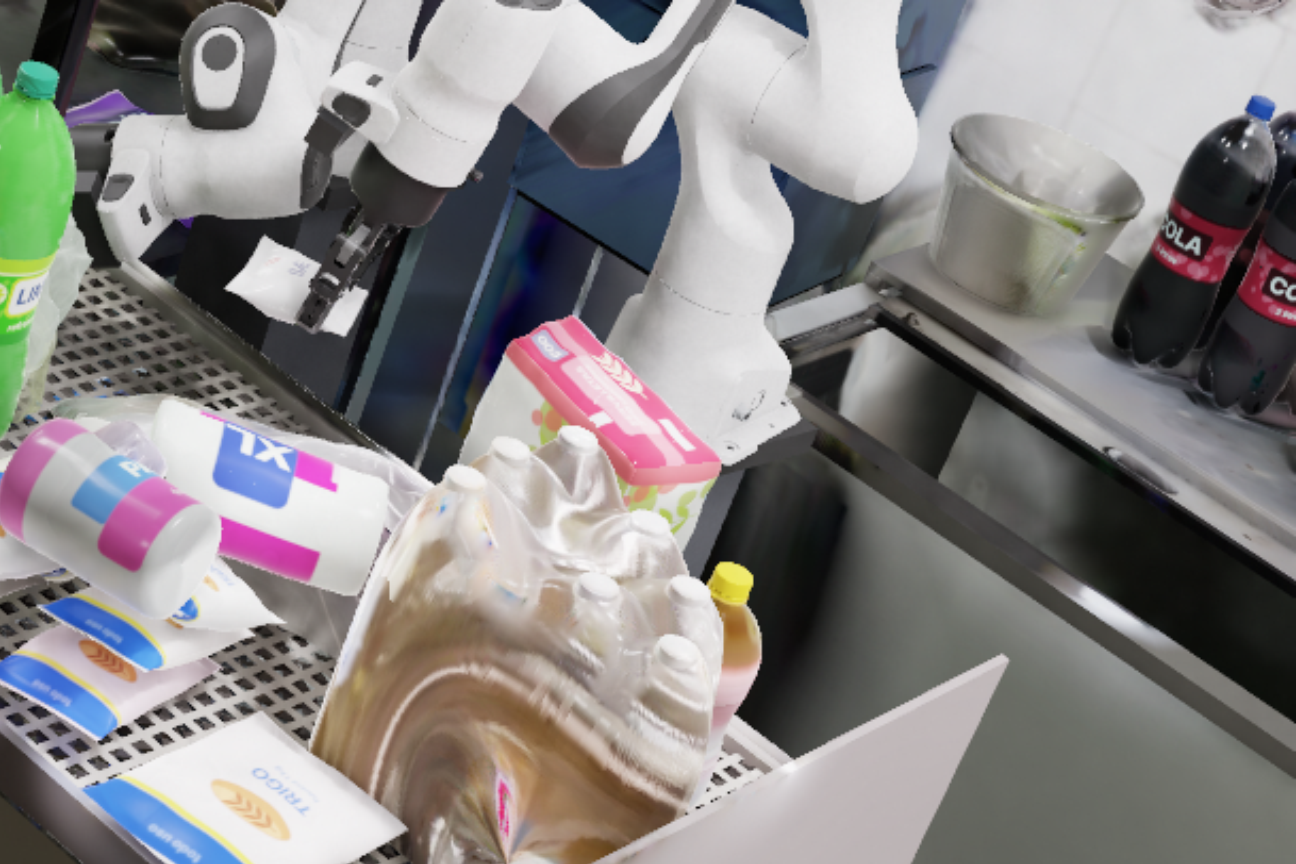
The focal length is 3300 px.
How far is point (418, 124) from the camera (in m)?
2.56
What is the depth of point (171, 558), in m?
2.34
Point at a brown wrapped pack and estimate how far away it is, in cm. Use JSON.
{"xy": [560, 688], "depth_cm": 229.8}
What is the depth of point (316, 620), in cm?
262.1
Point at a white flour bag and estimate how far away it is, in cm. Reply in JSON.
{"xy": [226, 833], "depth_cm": 230.6}
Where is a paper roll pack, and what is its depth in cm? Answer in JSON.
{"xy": [290, 509], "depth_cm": 246.1}
